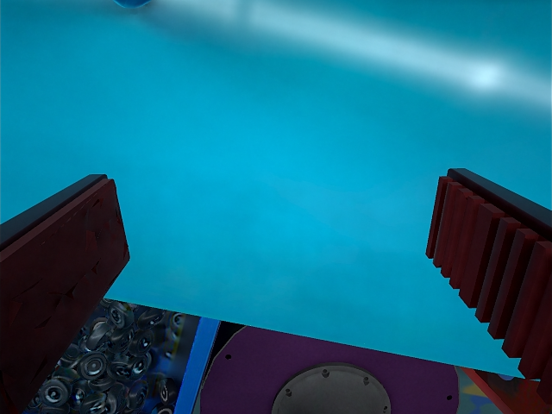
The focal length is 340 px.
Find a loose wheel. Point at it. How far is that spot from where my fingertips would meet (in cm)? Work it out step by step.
Where the fingertips would meet: pixel (278, 217), depth ≈ 8.1 cm
Loose wheel: pixel (118, 309), depth ≈ 38.7 cm
Ahead = object depth − fingertip depth = 38.7 − 8.1 = 30.6 cm
Right of the fingertips ≈ -17.7 cm
Down from the fingertips ≈ 11.2 cm
Total distance = √(ahead² + right² + down²) = √(30.6² + (-17.7)² + 11.2²) = 37.1 cm
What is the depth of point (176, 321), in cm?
44.9
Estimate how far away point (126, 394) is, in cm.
46.2
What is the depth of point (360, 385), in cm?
69.2
